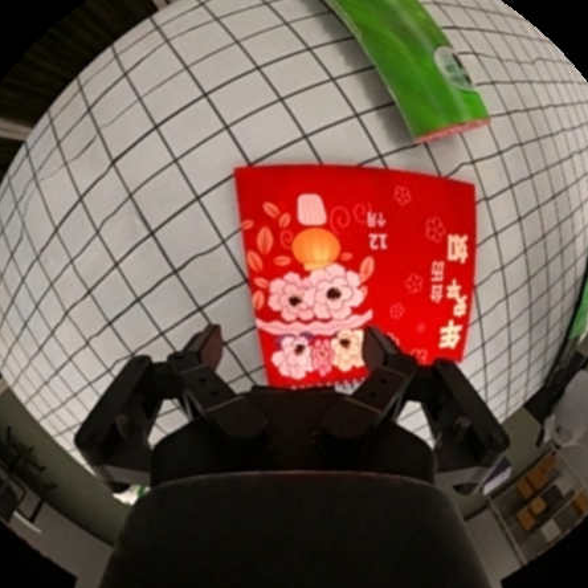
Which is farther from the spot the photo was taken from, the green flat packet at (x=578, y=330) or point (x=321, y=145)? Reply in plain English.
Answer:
It's the green flat packet at (x=578, y=330).
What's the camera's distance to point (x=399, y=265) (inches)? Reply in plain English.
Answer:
It's roughly 7.6in from the lens.
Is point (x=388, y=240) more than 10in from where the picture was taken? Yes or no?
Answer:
no
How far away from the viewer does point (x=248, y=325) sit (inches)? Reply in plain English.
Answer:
8.2in from the camera.
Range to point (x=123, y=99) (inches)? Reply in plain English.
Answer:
That's 5.6in.
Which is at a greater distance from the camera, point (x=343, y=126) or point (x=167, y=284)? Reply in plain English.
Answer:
Point (x=167, y=284) lies farther out.
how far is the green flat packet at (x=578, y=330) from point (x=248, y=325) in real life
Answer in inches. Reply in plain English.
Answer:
My estimate is 19.8in.
